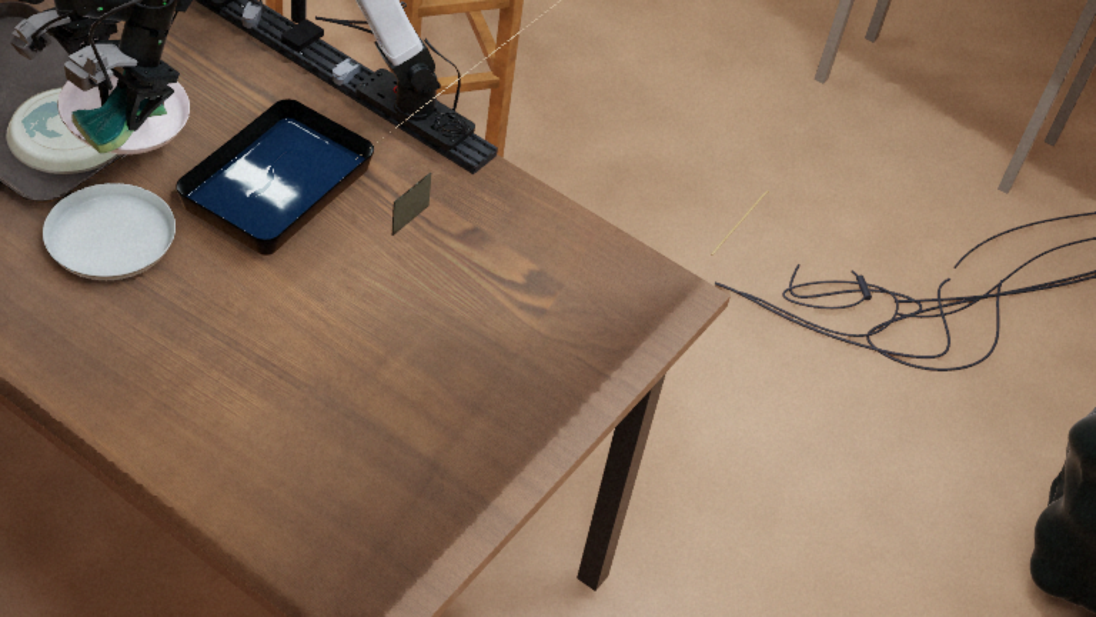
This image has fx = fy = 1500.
[request] Tell me the width of the white plate seen at [104, 216] in the real world. (in metres) Just the number.
[reply] 0.18
[request] The white plate seen at [104, 216] — depth in metres? Just the number.
[reply] 2.19
